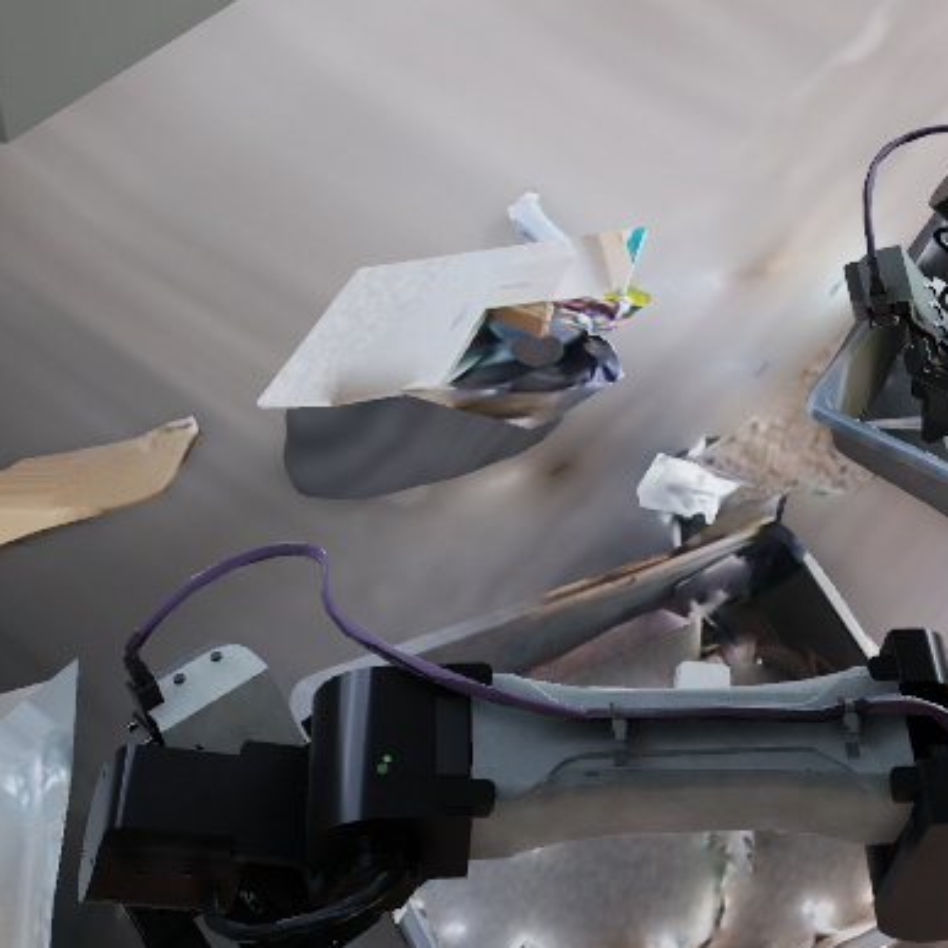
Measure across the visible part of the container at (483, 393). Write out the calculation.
Actual size ~ 25.4 cm
Edge pixels: (291, 482), (603, 338)
Size in the image = sqrt((603 - 291)**2 + (482 - 338)**2) = 344 px
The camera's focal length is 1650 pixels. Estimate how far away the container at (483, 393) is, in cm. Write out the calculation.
Depth = focal length * actual size / size in the image = 1650 * 25.4 / 344 = 121.8 cm
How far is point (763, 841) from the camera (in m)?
1.082
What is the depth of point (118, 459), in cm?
122.4
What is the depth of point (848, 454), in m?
1.323
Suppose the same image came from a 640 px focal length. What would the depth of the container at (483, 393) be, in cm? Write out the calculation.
Depth = focal length * actual size / size in the image = 640 * 25.4 / 344 = 47.3 cm
